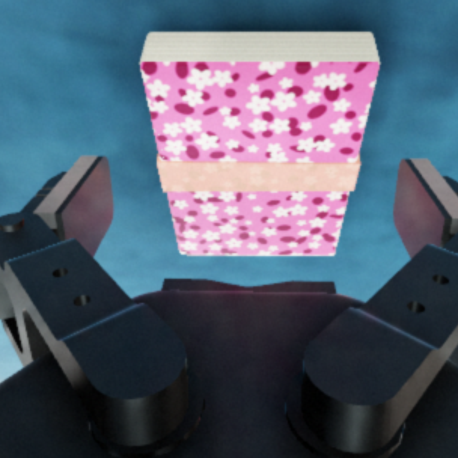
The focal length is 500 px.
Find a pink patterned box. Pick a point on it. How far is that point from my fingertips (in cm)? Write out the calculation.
Where the fingertips would meet: pixel (252, 178), depth ≈ 15.6 cm
Pink patterned box: pixel (216, 97), depth ≈ 13.1 cm
Ahead = object depth - fingertip depth = 13.1 - 15.6 = -2.5 cm
Right of the fingertips ≈ -1.0 cm
Down from the fingertips ≈ -2.2 cm
Straight-line distance = sqrt(ahead^2 + right^2 + down^2) = sqrt((-2.5)^2 + (-1.0)^2 + (-2.2)^2) = 3.5 cm
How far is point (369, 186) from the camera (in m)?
0.180
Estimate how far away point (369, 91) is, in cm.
12.8
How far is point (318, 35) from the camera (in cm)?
12.9
